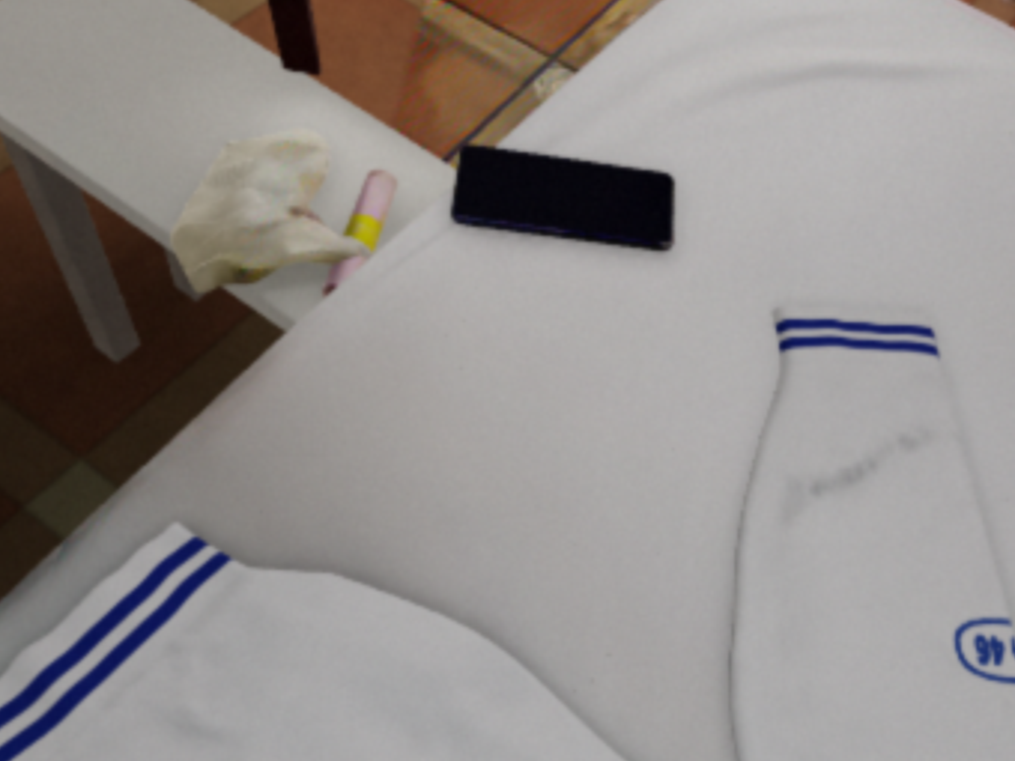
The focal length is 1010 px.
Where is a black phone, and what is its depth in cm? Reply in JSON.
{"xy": [565, 198], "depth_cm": 71.4}
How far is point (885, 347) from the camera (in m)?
0.68
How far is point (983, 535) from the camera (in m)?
0.62
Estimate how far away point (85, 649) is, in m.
0.51
